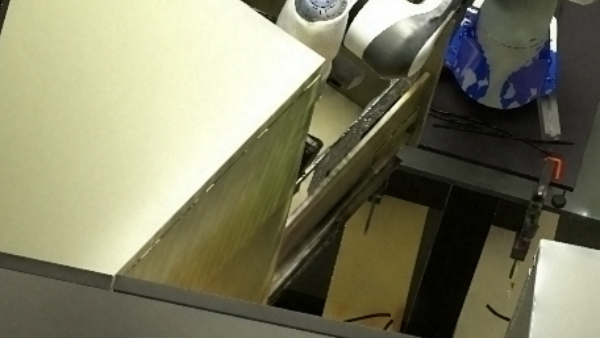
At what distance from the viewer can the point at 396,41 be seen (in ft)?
12.00

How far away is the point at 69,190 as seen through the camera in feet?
10.69

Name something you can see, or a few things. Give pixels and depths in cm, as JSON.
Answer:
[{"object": "beige flat panel", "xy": [69, 276], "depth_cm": 267.5}]

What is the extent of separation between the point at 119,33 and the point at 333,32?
0.35 m

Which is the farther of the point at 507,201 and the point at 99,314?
the point at 507,201

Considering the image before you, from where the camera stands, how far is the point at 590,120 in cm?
457.4

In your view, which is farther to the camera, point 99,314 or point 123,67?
point 123,67

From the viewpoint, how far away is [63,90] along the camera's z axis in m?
3.33

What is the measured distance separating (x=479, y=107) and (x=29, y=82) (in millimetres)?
1366

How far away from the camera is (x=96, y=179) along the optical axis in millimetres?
3271

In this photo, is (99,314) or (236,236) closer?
(99,314)

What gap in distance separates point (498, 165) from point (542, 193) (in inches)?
3.98

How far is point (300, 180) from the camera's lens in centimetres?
378.0

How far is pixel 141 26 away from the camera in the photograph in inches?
133.86

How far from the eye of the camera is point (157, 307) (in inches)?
105.03

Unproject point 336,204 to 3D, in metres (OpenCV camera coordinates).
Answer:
(0.051, 0.050, 4.005)

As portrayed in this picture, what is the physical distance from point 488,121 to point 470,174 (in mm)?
102

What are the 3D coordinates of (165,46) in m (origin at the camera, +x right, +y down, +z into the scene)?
(-0.161, -0.146, 3.388)
